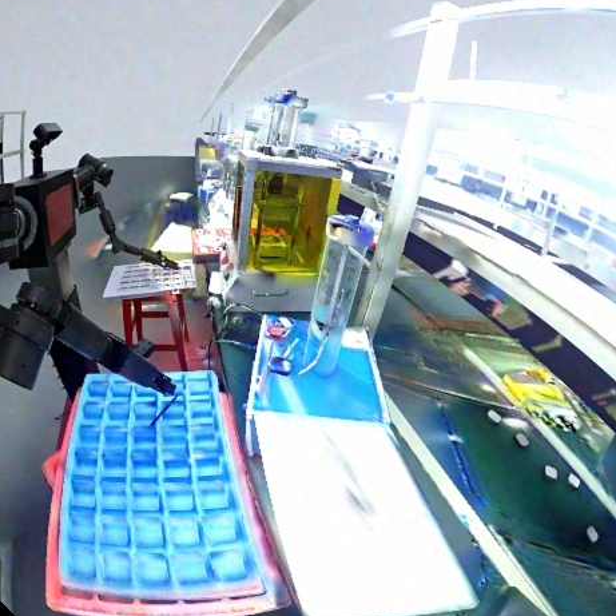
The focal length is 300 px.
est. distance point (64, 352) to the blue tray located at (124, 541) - 36.7 inches
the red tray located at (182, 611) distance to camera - 10.4 inches
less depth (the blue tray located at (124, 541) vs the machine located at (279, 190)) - the blue tray
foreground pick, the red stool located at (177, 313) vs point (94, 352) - point (94, 352)
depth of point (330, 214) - 35.6 inches
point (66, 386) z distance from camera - 40.1 inches
